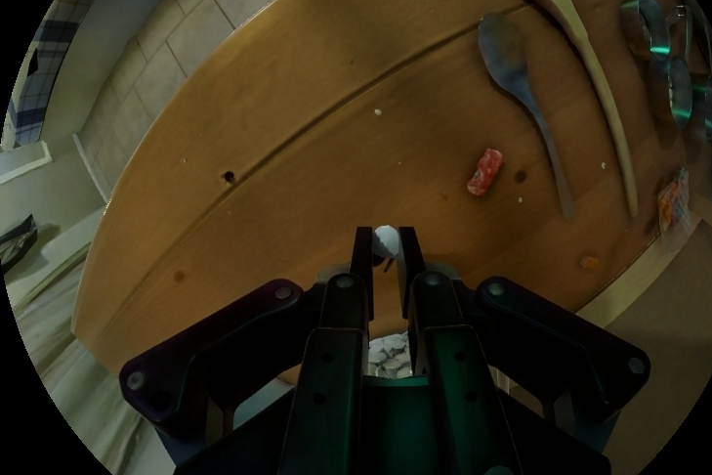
Q1. Where is the metal spoon seen at column 513, row 66 left-right relative to the gripper fingers, and how far?
A1. Looks like 83mm to the right.

Q2. left/right + up/down from the gripper's centerline to the measuring cup seen at column 652, row 105
A2. Shift 254mm to the right and 98mm up.

Q3. Up or down, going by the wrist camera, to point the end effector at the metal spoon seen at column 513, row 66?
A3. Up, as the camera sees it.

Q4. Guess how far the measuring cup seen at column 652, row 105 is from the lens.
A4. Approximately 130mm.

Q5. In the direction the gripper is pointing, how far off is the metal spoon seen at column 513, row 66?
A5. Approximately 51mm.

